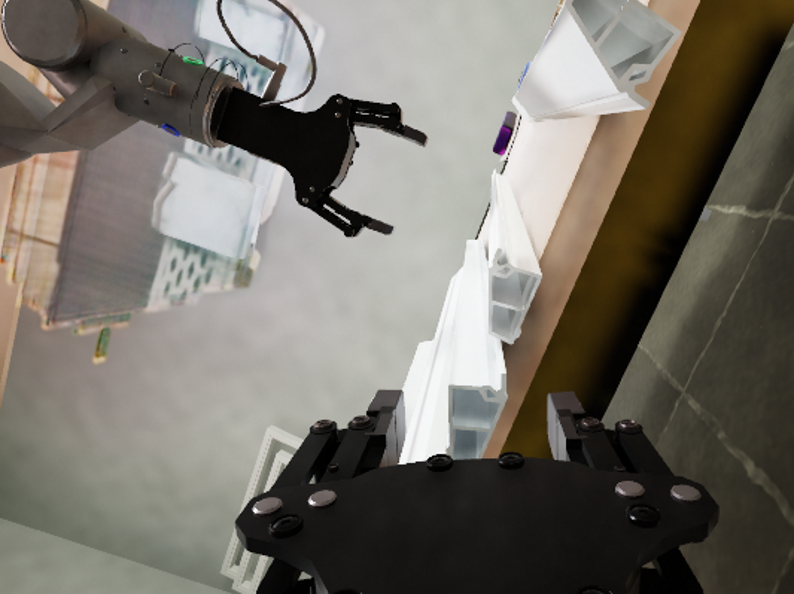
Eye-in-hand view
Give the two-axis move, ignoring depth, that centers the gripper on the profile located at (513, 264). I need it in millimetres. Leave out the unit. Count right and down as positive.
13, -46
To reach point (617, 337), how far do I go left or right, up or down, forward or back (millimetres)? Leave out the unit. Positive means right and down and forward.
63, -7, 67
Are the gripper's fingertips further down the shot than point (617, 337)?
yes
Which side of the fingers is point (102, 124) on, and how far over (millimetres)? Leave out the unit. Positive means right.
-286
